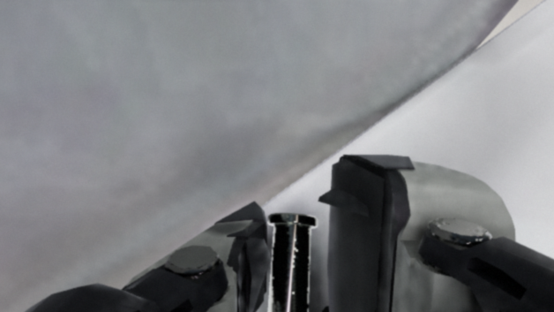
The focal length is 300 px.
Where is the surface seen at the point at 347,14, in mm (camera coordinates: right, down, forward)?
(22, -44, 95)

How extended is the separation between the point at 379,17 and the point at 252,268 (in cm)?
8.6

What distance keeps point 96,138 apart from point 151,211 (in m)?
0.04

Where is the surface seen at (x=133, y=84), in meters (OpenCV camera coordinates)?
(-0.040, -0.020, 0.084)

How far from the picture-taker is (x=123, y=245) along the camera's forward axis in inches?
4.69

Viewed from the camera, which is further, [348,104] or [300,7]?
[348,104]

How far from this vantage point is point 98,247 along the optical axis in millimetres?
113

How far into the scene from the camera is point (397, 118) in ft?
0.40

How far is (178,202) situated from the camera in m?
0.12

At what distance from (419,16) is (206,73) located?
0.07 meters

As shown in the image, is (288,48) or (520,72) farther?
(520,72)

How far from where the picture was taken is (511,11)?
110.0 centimetres

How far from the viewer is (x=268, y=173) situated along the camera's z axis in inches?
5.25

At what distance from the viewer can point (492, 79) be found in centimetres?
12.8

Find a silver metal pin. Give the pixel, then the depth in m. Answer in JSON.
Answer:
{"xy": [286, 262], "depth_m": 0.087}

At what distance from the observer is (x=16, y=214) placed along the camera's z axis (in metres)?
0.09

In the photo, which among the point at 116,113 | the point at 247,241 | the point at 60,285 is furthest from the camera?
the point at 60,285

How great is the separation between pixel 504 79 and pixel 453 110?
0.03 meters
